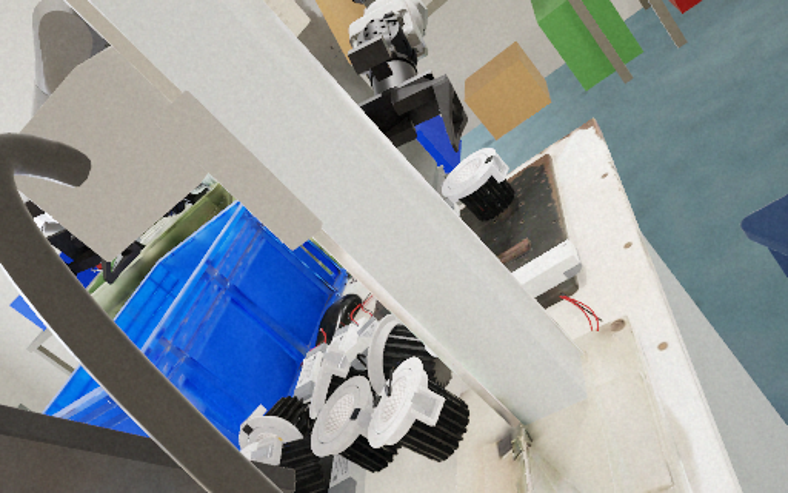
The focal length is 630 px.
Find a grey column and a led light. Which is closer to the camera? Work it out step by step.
Grey column: pixel (328, 139), depth ≈ 39.5 cm
Led light: pixel (420, 422), depth ≈ 55.1 cm
Comparison: 39.5 < 55.1
Closer: grey column
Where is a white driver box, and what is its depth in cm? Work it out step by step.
Position in the image: (562, 268)
Opposite edges: (541, 255), (558, 284)
Apparent size = √((558 - 541)² + (284 - 255)²) = 34 px
Real size ≈ 3.5 cm
Depth = focal length × real size / apparent size = 630 × 3.5 / 34 = 64.9 cm
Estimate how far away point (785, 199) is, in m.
1.10
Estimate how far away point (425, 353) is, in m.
0.63
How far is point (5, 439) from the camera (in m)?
0.38
